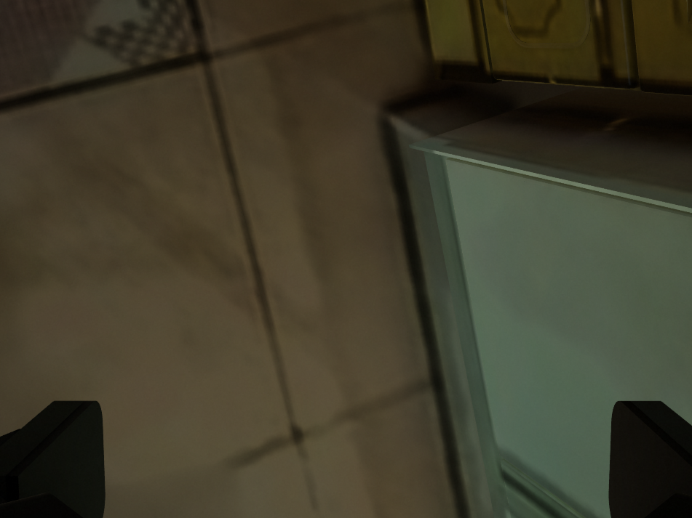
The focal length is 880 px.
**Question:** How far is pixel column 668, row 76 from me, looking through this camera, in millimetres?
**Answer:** approx. 744 millimetres

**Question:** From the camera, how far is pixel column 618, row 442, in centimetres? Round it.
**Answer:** approx. 14 centimetres

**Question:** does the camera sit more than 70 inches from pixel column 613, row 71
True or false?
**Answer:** false

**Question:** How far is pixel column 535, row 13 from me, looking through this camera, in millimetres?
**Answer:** approx. 876 millimetres

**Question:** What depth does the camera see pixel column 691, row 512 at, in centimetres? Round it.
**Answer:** approx. 8 centimetres

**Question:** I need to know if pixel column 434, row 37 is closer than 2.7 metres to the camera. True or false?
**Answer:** true

